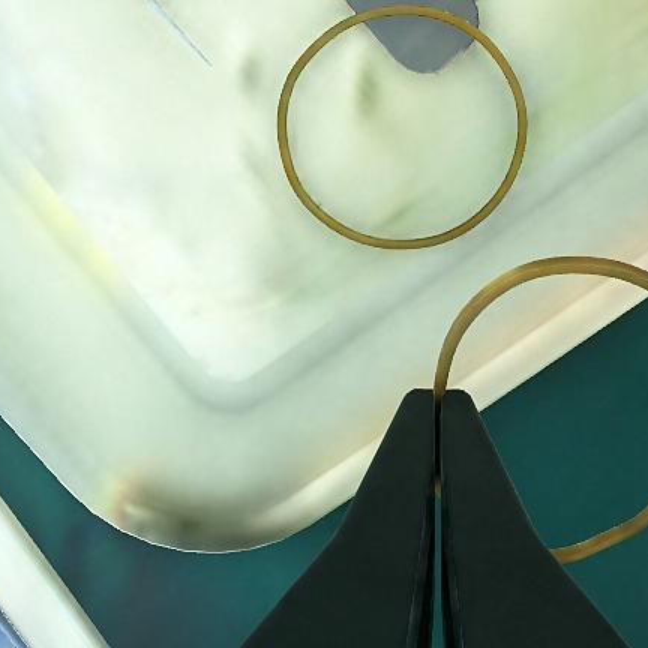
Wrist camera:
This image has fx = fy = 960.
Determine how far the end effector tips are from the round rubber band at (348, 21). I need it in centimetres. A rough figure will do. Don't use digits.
eight centimetres
